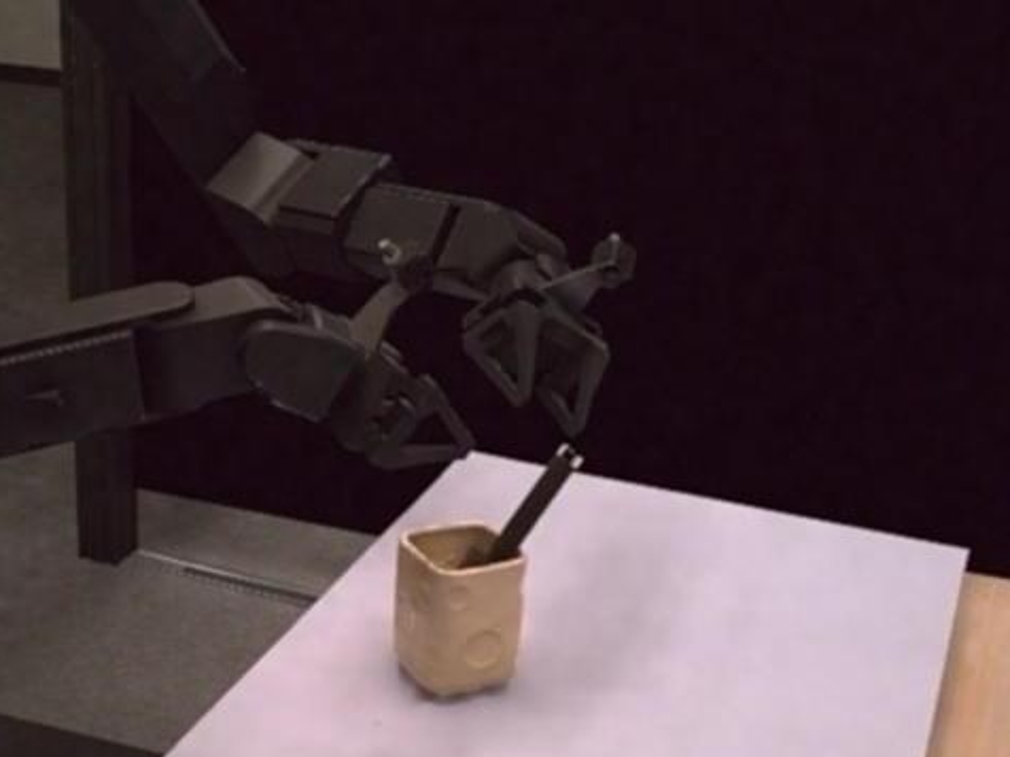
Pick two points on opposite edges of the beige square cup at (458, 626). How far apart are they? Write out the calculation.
True span ≈ 13.7 cm
Endpoints: (455, 693), (463, 522)
Span in the image = √((463 - 455)² + (693 - 522)²) = 171 px
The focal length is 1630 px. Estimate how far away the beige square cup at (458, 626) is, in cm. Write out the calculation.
Depth = focal length · true span / span in the image = 1630 · 13.7 / 171 = 130.6 cm
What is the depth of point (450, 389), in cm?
253.1
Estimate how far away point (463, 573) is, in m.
1.209
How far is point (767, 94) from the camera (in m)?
2.227
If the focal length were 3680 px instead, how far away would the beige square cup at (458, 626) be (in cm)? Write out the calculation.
Depth = focal length · true span / span in the image = 3680 · 13.7 / 171 = 294.8 cm
